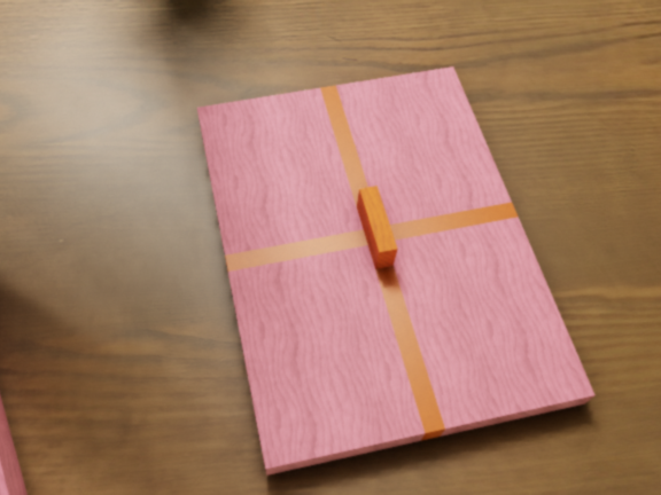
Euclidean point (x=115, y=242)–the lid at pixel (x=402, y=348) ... 239 millimetres
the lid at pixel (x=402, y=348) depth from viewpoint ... 492 millimetres
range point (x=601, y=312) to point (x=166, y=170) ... 364 millimetres
